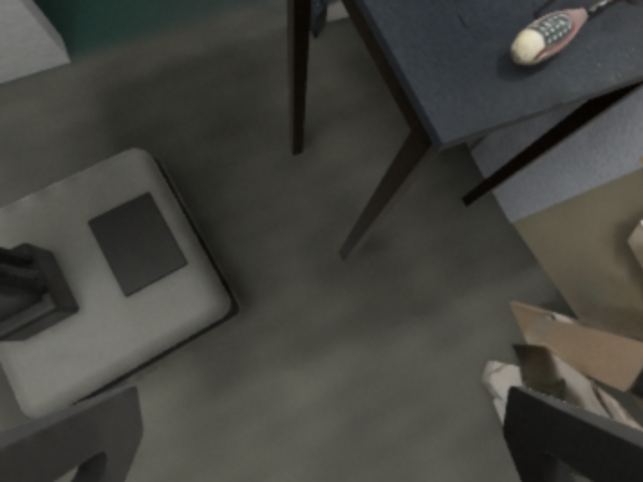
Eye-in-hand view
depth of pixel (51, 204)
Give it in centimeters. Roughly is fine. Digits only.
84
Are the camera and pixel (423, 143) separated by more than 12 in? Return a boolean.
true
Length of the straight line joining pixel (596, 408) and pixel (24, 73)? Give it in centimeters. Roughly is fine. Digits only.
178
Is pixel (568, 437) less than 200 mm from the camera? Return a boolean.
true
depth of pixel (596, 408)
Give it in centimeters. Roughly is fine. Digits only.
84
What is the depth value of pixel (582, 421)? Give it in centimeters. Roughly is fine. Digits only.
6
